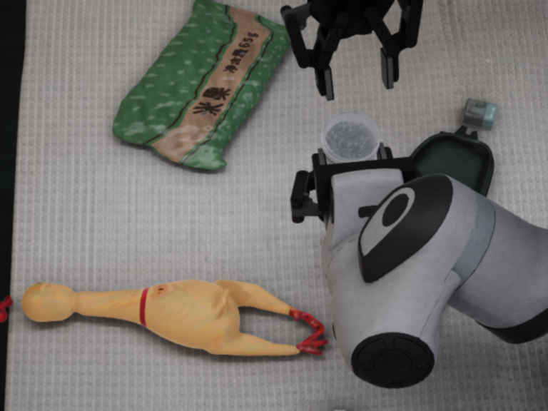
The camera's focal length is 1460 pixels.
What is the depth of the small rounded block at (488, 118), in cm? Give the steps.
Real size ≈ 2.8 cm
Edges: (487, 128), (492, 103)
Apparent size = √((492 - 487)² + (128 - 103)²) = 25 px
Distance from the camera = focal length × real size / apparent size = 1460 × 2.8 / 25 = 163.5 cm
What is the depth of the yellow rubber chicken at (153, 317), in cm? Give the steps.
Real size ≈ 29.6 cm
Edges: (28, 317), (313, 317)
Apparent size = 313 - 28 = 285 px
Distance from the camera = focal length × real size / apparent size = 1460 × 29.6 / 285 = 151.6 cm
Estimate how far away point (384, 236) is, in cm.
121.3
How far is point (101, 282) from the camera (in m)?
1.570
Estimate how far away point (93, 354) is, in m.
1.536
